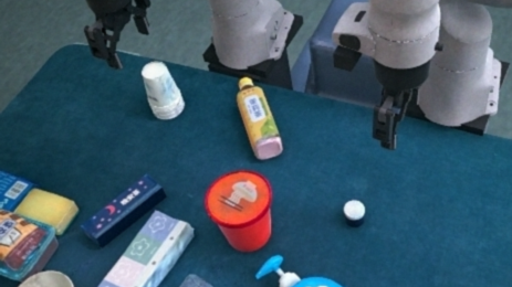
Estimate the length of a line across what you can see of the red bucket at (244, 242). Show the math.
True size: about 8.3 cm
Edges: (228, 240), (270, 226)
Size in pixels = sqrt((270 - 228)^2 + (240 - 226)^2) = 44 px
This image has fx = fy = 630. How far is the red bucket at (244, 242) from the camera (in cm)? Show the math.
Depth = focal length * true size / size in pixels = 630 * 8.3 / 44 = 118.8 cm
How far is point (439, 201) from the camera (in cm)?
119.8
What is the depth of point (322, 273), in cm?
113.6
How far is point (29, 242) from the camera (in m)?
1.171
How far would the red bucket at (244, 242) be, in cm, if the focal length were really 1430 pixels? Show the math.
Depth = focal length * true size / size in pixels = 1430 * 8.3 / 44 = 269.8 cm
